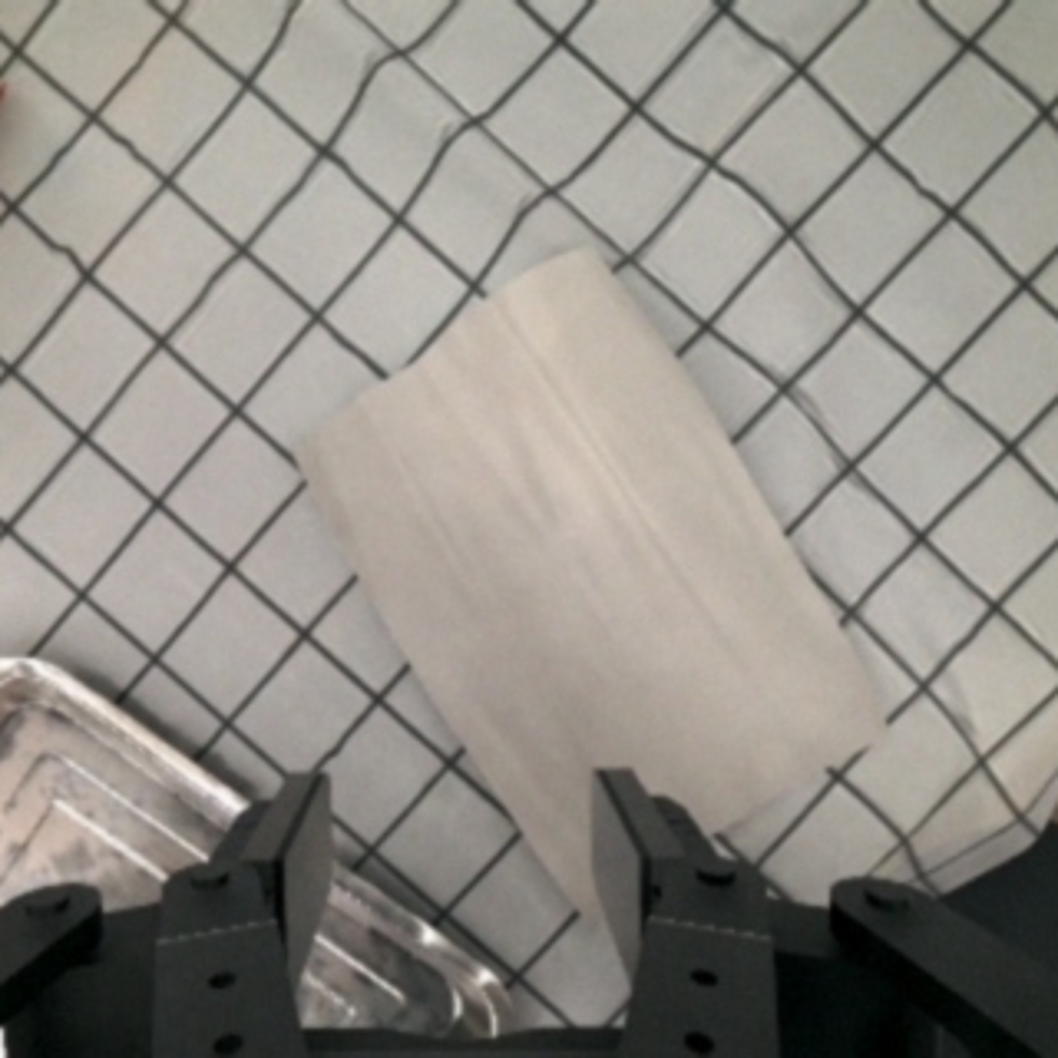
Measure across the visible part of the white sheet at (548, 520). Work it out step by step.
Actual size ≈ 21.5 cm
Opposite edges: (432, 344), (745, 816)
Apparent size = √((745 - 432)² + (816 - 344)²) = 566 px
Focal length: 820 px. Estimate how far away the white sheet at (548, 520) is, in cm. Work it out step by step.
Depth = focal length × actual size / apparent size = 820 × 21.5 / 566 = 31.1 cm
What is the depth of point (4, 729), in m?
0.323
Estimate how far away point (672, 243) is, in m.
0.304
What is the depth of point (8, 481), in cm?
31.9
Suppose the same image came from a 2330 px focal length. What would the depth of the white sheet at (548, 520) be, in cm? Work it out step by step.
Depth = focal length × actual size / apparent size = 2330 × 21.5 / 566 = 88.5 cm
